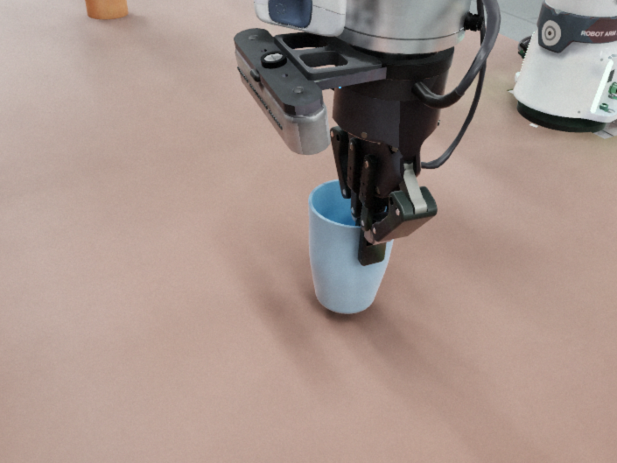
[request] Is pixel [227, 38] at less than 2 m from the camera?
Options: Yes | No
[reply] Yes
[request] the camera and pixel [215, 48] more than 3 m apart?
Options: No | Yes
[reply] No
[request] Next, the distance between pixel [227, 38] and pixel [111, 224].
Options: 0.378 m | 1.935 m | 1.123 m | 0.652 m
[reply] 0.652 m
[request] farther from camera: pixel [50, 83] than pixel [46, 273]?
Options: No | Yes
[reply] Yes
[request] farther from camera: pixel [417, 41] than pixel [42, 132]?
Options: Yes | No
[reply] No
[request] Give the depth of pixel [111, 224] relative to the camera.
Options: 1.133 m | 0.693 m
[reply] 0.693 m
